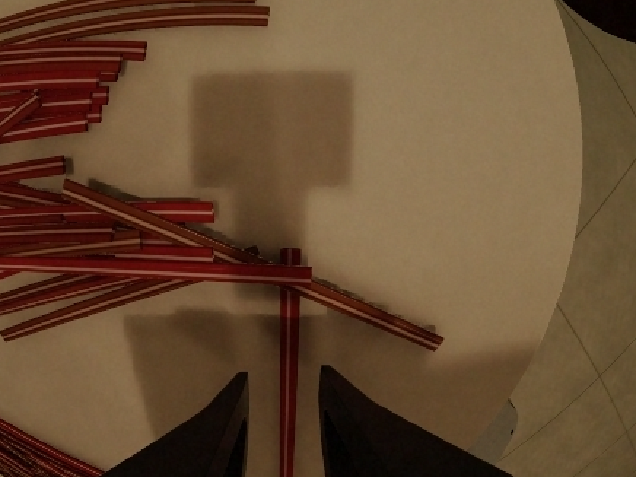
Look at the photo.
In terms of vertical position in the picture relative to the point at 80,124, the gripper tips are further down.
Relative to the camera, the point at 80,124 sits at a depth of 9.2 centimeters.
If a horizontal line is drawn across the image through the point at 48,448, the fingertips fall above it.
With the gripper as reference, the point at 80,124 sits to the left.
